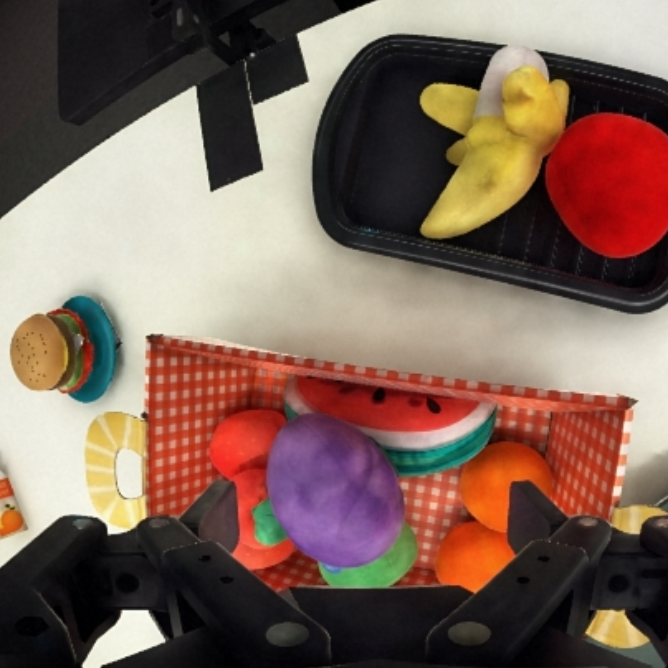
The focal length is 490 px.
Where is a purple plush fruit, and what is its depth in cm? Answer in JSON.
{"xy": [331, 510], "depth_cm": 21.7}
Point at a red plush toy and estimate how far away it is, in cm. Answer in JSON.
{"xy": [614, 195], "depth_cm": 21.2}
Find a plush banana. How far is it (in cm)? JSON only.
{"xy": [510, 88], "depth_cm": 21.9}
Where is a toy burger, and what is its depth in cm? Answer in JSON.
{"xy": [53, 344], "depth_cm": 35.3}
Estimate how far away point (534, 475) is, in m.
0.26
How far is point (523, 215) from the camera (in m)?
0.30
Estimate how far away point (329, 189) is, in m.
0.31
